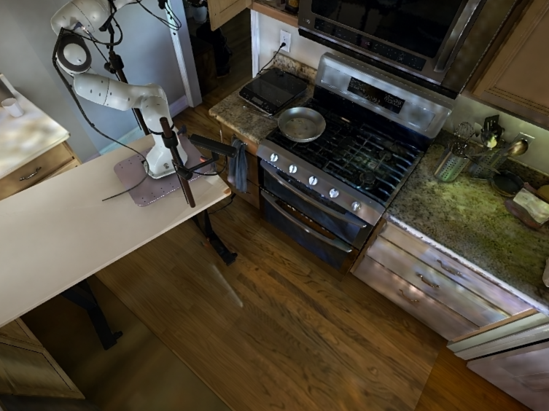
Operator: How far away does the spot at pixel (269, 300) sit from the point where this was shot?
(A) 0.46 metres (B) 2.15 metres (C) 0.99 metres
Robot: B
Operator: How far is the small black dish at (505, 186) from the drawer at (477, 312)?
(A) 0.07 metres (B) 0.66 metres (C) 0.15 metres (D) 0.32 metres
Robot: B
Operator: If you measured straight from the spot at pixel (504, 152) to the spot at pixel (269, 300) with a ruler, what would you get?
(A) 0.46 metres (B) 1.63 metres (C) 0.86 metres
Robot: B
Operator: Distance, the silver frying pan at (310, 119) to the silver utensil holder at (439, 170)?
(A) 3.89 metres (B) 0.75 metres (C) 2.24 metres (D) 1.29 metres
Robot: B
Operator: From where this photo was taken, how far away is the silver utensil holder at (439, 170)?
(A) 1.60 metres (B) 2.51 metres (C) 1.02 metres
Robot: A
Operator: How far off is the silver frying pan at (310, 119) from whoever took this picture?
(A) 1.07 metres (B) 5.16 metres (C) 1.81 metres (D) 3.06 metres
Robot: C
